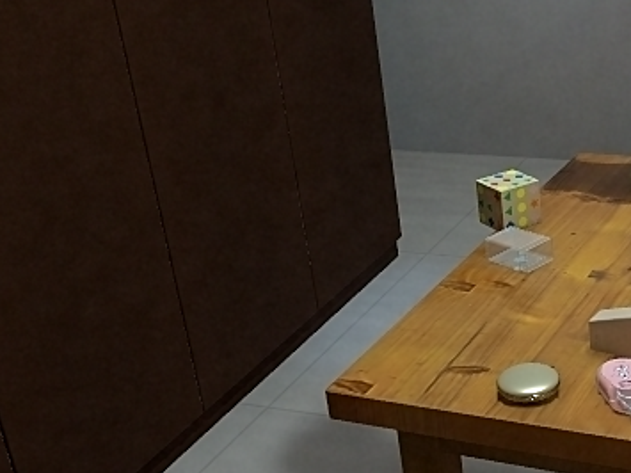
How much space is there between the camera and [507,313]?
3.607 feet

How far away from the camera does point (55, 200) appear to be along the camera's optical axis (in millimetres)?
1889

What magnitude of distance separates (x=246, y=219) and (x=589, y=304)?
4.340 feet

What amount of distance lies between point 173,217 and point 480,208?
0.94 m

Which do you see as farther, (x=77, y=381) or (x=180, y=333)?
(x=180, y=333)

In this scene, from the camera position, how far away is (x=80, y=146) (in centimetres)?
192.8

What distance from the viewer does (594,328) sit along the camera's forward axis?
38.98 inches

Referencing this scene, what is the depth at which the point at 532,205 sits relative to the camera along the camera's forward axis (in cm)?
129.3

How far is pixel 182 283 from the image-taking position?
217.8cm

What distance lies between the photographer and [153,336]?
211.8 cm

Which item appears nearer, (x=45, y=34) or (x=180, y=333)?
(x=45, y=34)

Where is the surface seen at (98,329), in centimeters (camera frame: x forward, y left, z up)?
(199.4, 35.8, -16.0)

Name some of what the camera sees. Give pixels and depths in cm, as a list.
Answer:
- beige box (608, 331): 98.1 cm
- clear plastic box (528, 251): 117.3 cm

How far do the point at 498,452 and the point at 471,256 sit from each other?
291 mm

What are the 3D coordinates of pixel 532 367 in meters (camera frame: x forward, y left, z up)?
(0.959, -0.191, -0.116)

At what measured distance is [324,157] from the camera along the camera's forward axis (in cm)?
259.1

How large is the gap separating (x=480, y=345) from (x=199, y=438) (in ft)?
4.39
